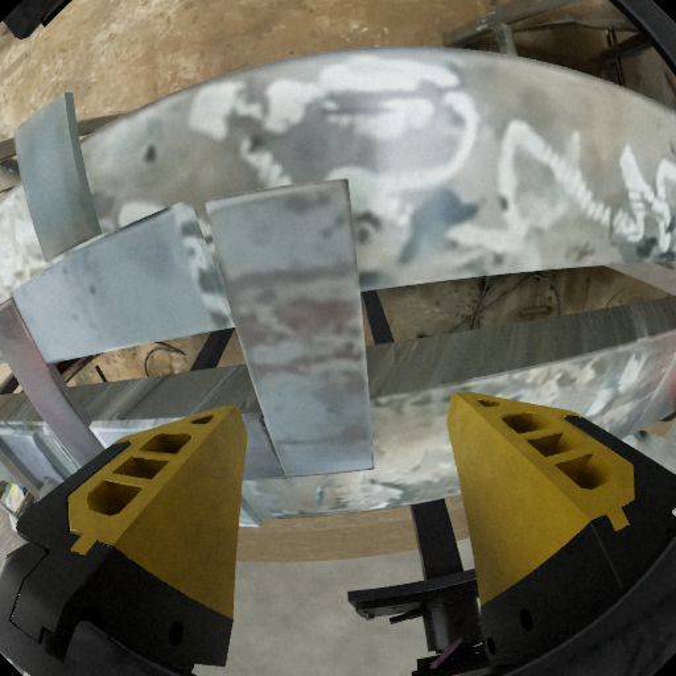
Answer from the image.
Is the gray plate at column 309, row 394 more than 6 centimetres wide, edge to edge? No
